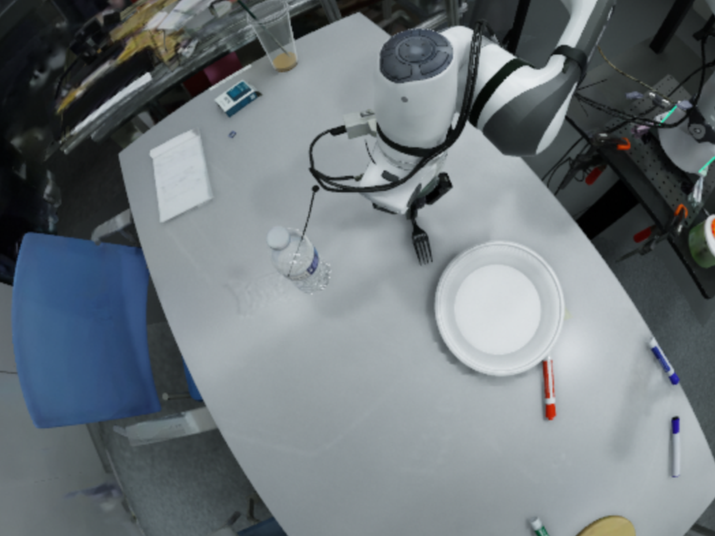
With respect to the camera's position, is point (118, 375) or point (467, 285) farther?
point (118, 375)

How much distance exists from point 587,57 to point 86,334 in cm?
105.4

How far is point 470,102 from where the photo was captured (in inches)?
12.39

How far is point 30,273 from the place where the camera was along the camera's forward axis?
573 millimetres

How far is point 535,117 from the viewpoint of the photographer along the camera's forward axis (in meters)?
0.291

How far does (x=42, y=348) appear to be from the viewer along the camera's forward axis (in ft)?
1.819

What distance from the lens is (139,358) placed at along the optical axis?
0.806m

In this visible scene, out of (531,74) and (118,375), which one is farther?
(118,375)

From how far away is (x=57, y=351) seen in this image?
0.589 m

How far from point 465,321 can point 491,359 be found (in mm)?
77

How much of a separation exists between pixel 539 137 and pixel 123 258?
97.7 cm

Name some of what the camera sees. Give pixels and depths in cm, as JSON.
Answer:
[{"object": "green tub", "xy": [708, 244], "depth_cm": 47.2}, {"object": "blue chair", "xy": [66, 298], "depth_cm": 65.2}, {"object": "white paper", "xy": [172, 172], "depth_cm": 71.3}, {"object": "plastic cup", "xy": [270, 11], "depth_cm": 61.0}, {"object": "clear water bottle", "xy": [299, 254], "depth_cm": 45.3}, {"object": "white plate", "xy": [480, 296], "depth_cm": 57.2}]

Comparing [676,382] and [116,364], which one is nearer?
[676,382]

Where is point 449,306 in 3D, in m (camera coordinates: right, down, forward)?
(0.150, 0.063, 0.565)

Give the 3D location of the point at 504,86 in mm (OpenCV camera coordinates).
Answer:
(145, -179, 300)

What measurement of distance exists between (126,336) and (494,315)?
34.30 inches

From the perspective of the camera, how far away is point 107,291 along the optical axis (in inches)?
30.24

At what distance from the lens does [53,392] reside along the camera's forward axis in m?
0.535
